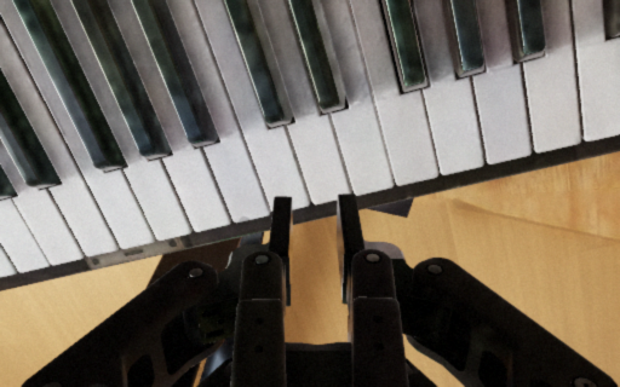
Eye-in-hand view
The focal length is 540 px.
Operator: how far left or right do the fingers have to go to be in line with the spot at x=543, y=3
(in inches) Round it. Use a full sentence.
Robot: The sideways correction needed to align the end effector with the spot at x=543, y=3 is 4 inches to the right.
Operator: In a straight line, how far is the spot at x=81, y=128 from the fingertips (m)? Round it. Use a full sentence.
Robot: Distance from the claw tips to the spot at x=81, y=128 is estimated at 0.14 metres.
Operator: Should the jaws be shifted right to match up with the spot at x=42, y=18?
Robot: nope
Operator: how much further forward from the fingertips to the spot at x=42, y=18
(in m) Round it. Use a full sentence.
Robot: The approach-axis offset between the TCP and the spot at x=42, y=18 is 0.09 metres.
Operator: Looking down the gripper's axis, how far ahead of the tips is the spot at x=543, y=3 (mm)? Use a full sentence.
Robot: Looking down the gripper's axis, the fingertips are behind the spot at x=543, y=3 by 81 millimetres.
